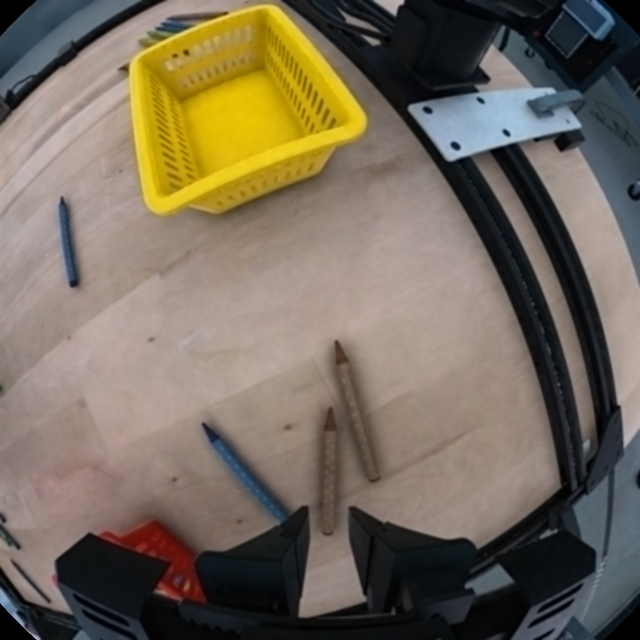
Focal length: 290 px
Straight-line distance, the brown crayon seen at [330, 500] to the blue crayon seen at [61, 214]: 299 millimetres.
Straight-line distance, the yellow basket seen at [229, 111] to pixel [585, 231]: 313 millimetres.
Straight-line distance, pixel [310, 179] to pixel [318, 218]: 29 millimetres.
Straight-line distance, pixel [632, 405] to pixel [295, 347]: 342 millimetres.
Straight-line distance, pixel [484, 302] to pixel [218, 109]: 240 millimetres.
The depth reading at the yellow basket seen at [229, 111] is 177 millimetres.
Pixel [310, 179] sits 176 millimetres from the camera.
